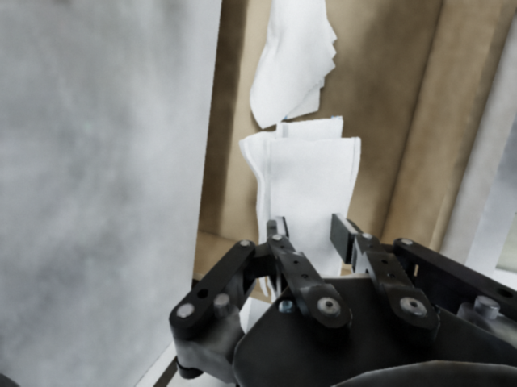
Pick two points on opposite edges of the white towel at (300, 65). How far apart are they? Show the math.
Real span ≈ 10.4 cm
Endpoints: (261, 56), (328, 72)
Span in pixels = √((328 − 261)² + (72 − 56)²) = 69 px
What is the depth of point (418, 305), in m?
0.07
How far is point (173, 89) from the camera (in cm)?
15.0
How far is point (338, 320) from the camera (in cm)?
6.2
